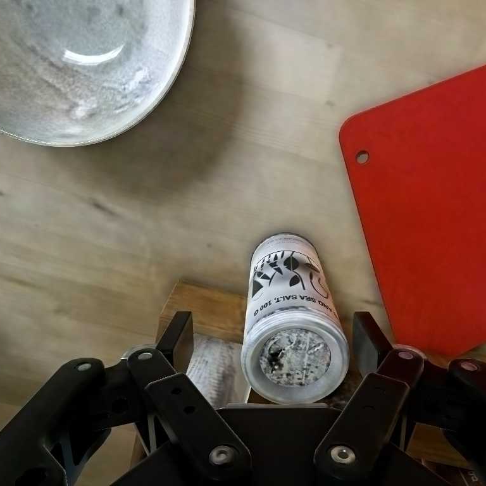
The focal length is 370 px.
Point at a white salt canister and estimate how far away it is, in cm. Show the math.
Pixel: (290, 363)
Edges: (245, 318), (338, 318)
Apparent span = 338 − 245 = 93 px
Physical span ≈ 4.5 cm
Distance from the camera = focal length × physical span ÷ apparent span = 370 × 4.5 ÷ 93 = 17.9 cm
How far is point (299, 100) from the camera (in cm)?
22.8
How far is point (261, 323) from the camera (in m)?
0.160
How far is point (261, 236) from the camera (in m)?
0.259
